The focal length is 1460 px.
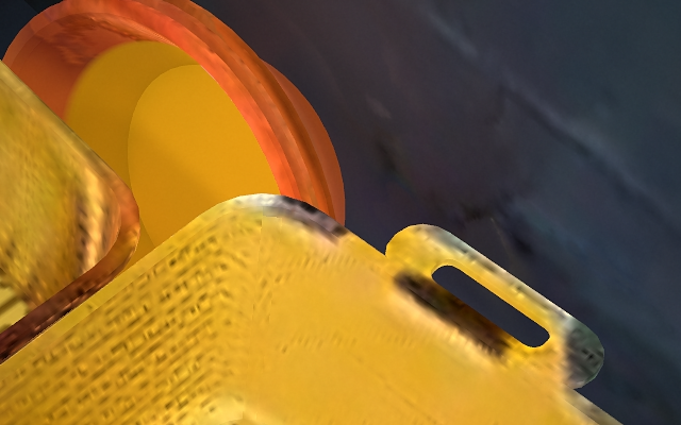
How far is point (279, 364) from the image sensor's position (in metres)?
0.535

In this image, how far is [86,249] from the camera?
589mm

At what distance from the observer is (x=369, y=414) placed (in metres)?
0.517

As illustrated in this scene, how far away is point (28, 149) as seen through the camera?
1.928ft

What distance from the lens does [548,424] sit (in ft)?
1.575

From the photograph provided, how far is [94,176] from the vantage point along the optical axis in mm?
560

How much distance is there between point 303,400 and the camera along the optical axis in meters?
0.531

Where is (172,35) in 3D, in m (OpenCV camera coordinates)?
(-0.084, -0.089, 0.727)

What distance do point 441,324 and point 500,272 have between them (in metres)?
0.030

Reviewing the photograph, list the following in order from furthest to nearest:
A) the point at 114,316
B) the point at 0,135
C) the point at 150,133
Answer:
1. the point at 150,133
2. the point at 0,135
3. the point at 114,316

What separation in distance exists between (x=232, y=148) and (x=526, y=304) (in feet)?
1.154

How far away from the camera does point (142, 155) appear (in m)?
0.876

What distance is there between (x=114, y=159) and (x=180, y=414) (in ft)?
1.246

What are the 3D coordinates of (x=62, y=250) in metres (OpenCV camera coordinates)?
(-0.116, 0.016, 0.604)

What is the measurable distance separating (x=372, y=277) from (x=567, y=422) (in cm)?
8.6

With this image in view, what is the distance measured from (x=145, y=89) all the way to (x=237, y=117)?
75 millimetres

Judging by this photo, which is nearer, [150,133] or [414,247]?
[414,247]

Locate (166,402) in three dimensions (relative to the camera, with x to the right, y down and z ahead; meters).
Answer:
(-0.062, 0.068, 0.522)

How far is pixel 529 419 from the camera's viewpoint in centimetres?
48.4

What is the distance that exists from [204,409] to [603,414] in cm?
14.9

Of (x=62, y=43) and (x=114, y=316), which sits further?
(x=62, y=43)

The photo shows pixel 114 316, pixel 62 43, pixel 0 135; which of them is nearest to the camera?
pixel 114 316
